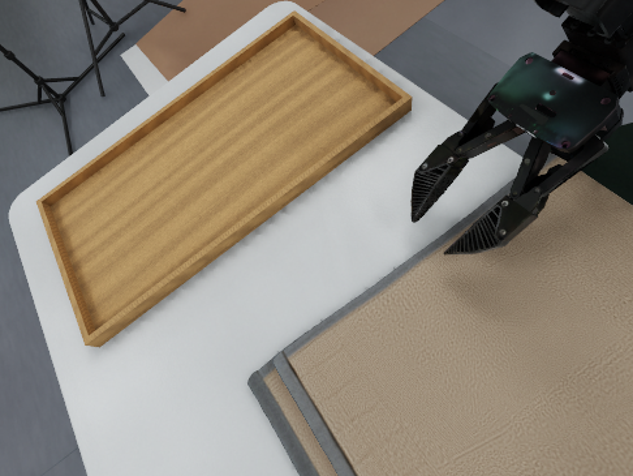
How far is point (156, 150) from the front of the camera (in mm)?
531

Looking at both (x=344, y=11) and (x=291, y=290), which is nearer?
(x=291, y=290)

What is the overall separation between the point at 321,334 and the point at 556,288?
0.229m

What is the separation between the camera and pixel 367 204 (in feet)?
1.466

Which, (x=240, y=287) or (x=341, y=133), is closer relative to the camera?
(x=240, y=287)

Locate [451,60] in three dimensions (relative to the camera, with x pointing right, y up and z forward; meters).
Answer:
(0.516, 0.693, 1.456)

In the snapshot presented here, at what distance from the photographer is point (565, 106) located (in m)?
0.288

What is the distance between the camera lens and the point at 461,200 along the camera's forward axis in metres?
0.429

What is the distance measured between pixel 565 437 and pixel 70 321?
54.8 centimetres

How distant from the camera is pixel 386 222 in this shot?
0.435 metres

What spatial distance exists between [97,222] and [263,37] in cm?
37.9

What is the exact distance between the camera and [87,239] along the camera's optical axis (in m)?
0.494

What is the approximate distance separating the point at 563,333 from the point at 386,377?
16.3 centimetres

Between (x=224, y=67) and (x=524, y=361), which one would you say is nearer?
(x=524, y=361)

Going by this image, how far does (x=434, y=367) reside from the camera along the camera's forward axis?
0.365 meters

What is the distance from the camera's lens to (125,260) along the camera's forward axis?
0.470 meters

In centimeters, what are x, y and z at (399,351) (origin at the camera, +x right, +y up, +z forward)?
(7.9, -11.0, 37.4)
